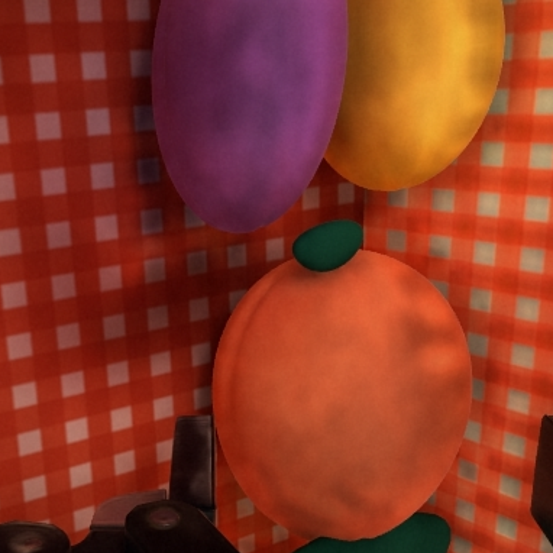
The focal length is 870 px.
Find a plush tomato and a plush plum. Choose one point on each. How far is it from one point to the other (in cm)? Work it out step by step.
Plush tomato: at (355, 414), depth ≈ 16.6 cm
Plush plum: at (271, 115), depth ≈ 13.9 cm
Gap in the image plane ≈ 5.4 cm
Depth gap = 16.6 − 13.9 = 2.7 cm
Distance = √(gap in the image plane² + depth gap²) = √(5.4² + 2.7²) = 6.0 cm
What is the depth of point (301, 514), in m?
0.182
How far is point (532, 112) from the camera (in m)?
0.174
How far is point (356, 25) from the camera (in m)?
0.165
